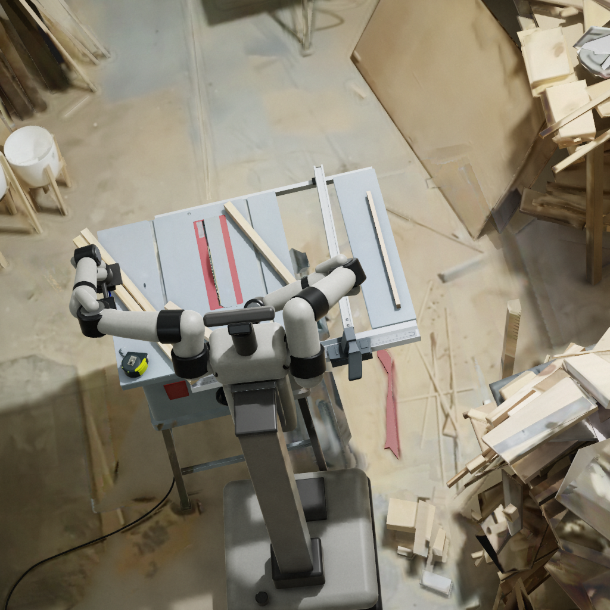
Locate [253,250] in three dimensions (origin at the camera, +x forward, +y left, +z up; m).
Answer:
(4.692, 0.156, 0.165)

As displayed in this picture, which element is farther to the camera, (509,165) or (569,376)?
(509,165)

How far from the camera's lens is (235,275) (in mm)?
4651

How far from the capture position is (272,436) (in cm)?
401.3

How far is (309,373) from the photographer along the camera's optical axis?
3986 mm

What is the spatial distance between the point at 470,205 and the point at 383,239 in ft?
3.663

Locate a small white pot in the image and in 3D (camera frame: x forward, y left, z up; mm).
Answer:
(39, 160), at (5857, 1002, 544)

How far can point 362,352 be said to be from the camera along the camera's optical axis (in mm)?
4463

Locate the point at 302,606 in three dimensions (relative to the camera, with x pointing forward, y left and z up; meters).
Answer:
(4.822, 0.008, -0.936)

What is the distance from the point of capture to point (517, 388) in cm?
419.8

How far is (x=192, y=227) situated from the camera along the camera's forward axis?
187.48 inches

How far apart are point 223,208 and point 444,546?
4.283 feet

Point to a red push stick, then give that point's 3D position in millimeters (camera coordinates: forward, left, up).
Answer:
[393,442], at (5270, -300, -468)

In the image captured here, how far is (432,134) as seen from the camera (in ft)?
19.085

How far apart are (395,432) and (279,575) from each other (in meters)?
0.751

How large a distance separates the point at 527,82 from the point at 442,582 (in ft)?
5.674

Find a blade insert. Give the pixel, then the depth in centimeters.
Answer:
(223, 271), 466.3 centimeters

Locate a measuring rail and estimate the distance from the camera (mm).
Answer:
(398,332), 4498 mm

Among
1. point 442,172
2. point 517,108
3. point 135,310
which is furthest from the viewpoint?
point 442,172

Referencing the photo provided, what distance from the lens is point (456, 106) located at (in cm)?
568.7

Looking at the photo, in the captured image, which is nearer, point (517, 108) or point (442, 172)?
point (517, 108)
